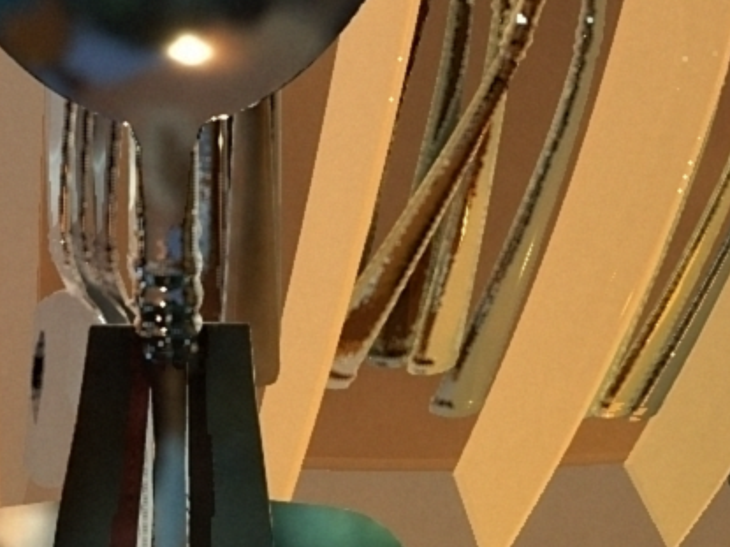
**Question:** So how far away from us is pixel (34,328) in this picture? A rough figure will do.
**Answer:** Somewhere near 20 centimeters.

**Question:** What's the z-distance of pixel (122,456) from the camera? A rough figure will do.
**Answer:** The camera is 7 centimeters from pixel (122,456).

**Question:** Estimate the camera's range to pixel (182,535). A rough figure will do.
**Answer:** I'd estimate 10 centimeters.

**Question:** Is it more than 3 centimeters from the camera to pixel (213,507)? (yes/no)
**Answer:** yes

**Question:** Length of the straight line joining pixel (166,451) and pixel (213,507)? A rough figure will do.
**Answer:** Just about 2 centimeters.

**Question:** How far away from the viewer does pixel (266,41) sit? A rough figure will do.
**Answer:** 7 centimeters.

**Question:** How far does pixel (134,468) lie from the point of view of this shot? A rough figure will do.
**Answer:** It's roughly 7 centimeters from the lens.

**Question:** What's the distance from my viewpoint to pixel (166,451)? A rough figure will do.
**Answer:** Somewhere near 9 centimeters.

